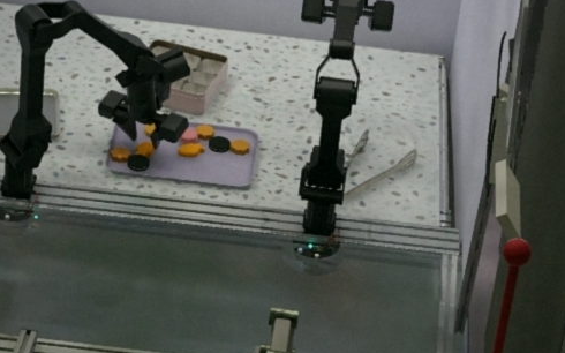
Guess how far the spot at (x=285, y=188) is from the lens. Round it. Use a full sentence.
The camera is separated from the spot at (x=285, y=188) by 438 cm.
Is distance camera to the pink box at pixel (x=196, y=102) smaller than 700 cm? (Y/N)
Y
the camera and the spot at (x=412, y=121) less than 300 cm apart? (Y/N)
N
